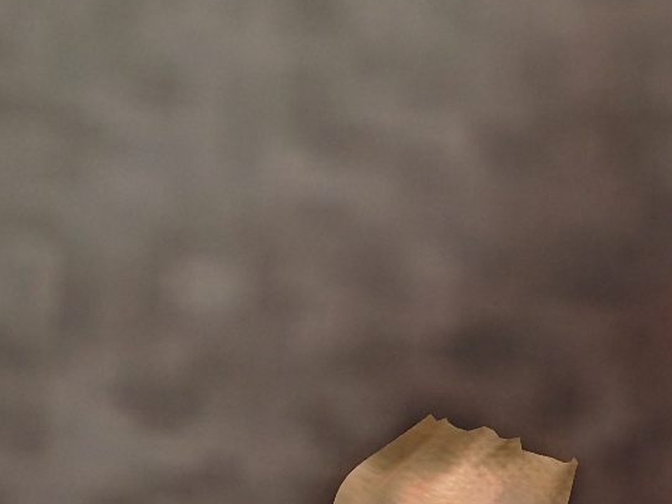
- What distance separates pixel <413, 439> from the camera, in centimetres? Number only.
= 19.8
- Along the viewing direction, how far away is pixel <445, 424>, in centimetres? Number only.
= 19.3
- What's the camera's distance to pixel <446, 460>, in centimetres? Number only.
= 19.0
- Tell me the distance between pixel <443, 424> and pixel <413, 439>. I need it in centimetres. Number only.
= 0.7
